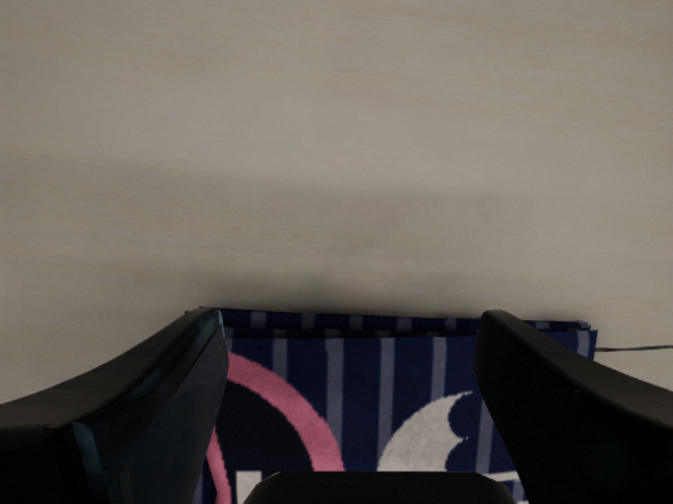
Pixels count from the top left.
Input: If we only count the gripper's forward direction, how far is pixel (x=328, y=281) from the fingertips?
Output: 9.4 cm
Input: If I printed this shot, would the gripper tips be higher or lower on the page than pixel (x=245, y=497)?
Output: higher
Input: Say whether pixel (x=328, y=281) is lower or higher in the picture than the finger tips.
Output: higher
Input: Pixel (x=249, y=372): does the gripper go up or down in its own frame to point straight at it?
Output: down
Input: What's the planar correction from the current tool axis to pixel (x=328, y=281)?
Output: 0.8 cm left, then 2.3 cm down
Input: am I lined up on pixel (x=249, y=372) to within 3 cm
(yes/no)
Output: no
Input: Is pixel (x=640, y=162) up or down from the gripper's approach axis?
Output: up
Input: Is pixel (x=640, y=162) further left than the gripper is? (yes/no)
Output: no
